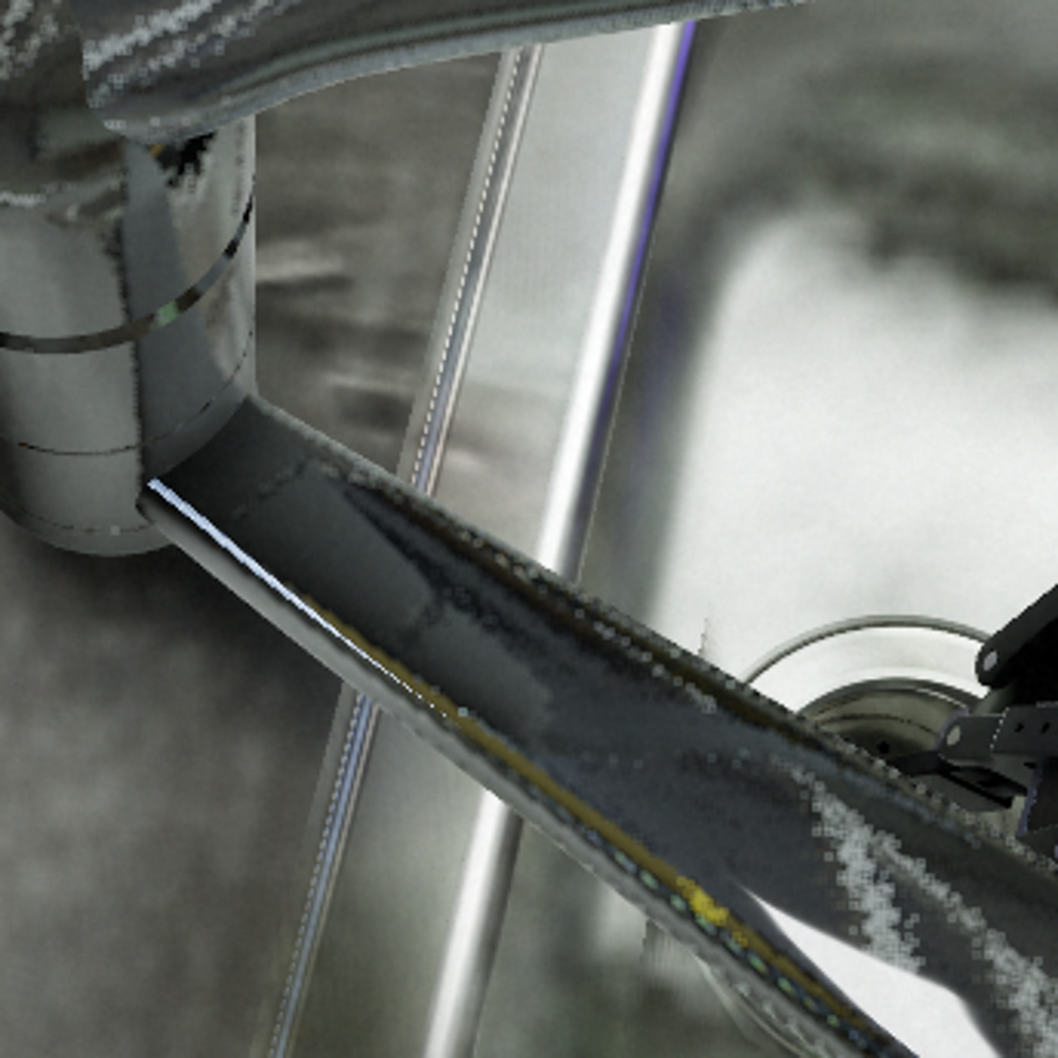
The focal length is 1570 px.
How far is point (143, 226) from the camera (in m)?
0.151
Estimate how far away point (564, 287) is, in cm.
24.5
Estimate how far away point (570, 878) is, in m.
0.371
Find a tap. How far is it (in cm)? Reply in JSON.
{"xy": [53, 226], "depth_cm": 14.6}
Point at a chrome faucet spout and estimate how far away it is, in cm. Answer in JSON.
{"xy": [865, 890], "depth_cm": 14.7}
